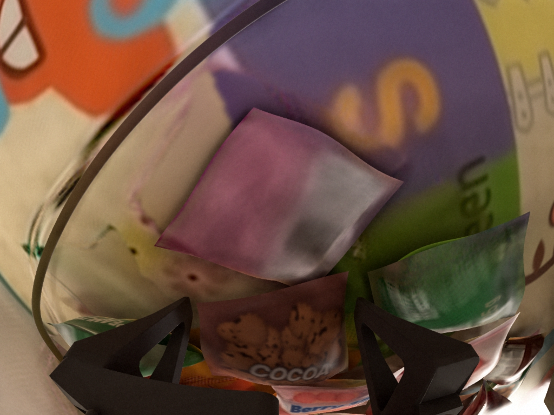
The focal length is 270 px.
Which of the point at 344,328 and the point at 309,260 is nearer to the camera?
the point at 309,260

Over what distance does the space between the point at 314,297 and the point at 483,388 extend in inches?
8.86

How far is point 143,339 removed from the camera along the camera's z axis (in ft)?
0.279

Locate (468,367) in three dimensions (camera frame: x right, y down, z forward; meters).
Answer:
(0.062, 0.052, 0.062)

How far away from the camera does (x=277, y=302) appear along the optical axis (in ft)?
0.386

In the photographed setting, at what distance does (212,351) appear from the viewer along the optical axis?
0.374 feet

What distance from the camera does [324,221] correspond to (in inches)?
4.07

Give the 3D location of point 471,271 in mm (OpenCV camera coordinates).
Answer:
(92, 30, 104)

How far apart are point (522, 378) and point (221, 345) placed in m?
0.344

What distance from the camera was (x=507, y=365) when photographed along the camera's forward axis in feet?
0.498

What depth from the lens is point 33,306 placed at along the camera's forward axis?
0.104m

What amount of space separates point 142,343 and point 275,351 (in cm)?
6.0

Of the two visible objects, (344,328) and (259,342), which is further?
(344,328)

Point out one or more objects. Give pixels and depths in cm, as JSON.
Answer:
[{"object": "brown biscuit packet", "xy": [302, 324], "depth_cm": 12.0}, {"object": "red packet", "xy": [493, 400], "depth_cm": 16.7}, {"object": "thin dark strip", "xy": [177, 72], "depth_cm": 9.0}, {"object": "pink packet", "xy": [274, 175], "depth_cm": 9.4}]

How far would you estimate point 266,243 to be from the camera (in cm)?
10.4

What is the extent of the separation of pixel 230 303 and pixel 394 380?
0.283 feet

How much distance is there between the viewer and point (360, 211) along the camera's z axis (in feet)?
0.354

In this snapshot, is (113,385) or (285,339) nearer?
(113,385)
